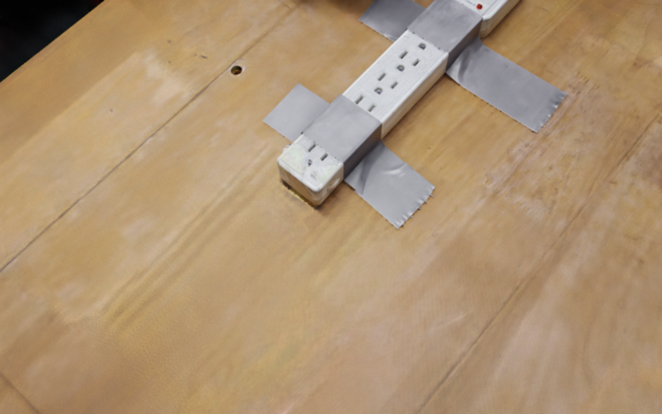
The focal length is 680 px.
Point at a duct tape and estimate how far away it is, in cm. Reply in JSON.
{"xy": [392, 200], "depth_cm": 53.1}
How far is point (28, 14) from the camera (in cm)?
160.1
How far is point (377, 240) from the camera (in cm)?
51.9
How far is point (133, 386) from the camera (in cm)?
48.0
